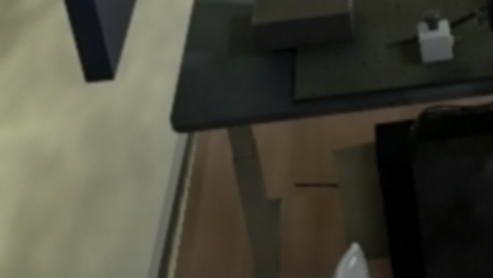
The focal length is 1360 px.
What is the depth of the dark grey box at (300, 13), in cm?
332.0
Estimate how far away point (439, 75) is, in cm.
314.1
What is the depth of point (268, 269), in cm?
373.9
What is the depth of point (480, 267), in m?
3.560
